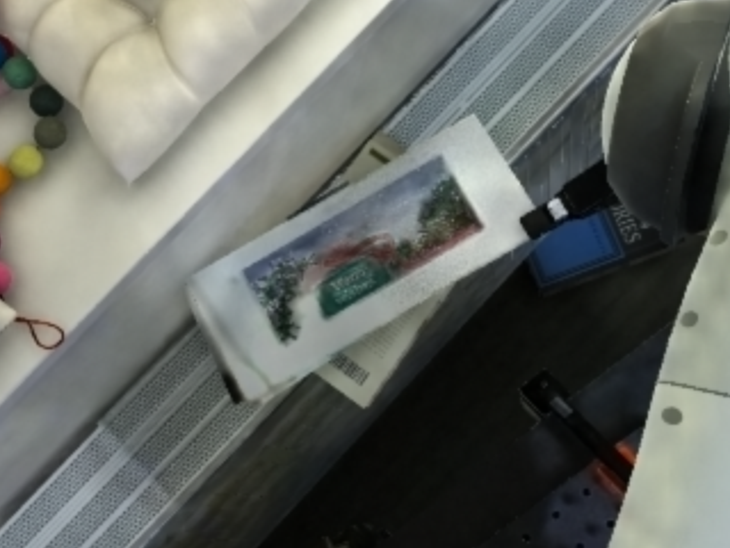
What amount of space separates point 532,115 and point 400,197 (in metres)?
0.172

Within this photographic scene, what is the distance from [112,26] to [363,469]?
861 mm

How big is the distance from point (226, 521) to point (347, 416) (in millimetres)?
192

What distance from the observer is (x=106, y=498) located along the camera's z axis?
3.342 feet

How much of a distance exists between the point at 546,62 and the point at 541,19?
4.6 centimetres

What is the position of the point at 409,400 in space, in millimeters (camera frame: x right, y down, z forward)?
(63, 179, 1535)

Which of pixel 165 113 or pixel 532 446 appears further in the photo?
pixel 165 113

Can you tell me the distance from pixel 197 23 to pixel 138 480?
1.468 ft

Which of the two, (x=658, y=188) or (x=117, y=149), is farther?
(x=117, y=149)

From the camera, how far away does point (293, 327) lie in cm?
95.7

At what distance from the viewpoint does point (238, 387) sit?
963 mm

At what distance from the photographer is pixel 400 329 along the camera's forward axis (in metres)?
0.983

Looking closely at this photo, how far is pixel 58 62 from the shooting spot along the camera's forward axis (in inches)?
32.99

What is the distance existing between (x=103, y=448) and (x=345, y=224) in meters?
0.324

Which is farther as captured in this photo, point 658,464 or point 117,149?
point 117,149

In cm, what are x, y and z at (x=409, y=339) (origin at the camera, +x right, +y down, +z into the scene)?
(4.0, 5.9, 98.2)

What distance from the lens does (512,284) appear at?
154.6 cm

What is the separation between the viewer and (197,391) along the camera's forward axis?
3.366 ft

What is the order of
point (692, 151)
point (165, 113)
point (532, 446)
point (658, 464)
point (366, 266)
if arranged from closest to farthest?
1. point (658, 464)
2. point (692, 151)
3. point (532, 446)
4. point (165, 113)
5. point (366, 266)

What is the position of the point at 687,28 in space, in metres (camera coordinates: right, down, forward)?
(0.131, -0.100, 0.441)

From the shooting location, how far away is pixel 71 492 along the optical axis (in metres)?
1.026

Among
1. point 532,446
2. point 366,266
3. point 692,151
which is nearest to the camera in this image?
point 692,151

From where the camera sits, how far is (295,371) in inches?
37.55
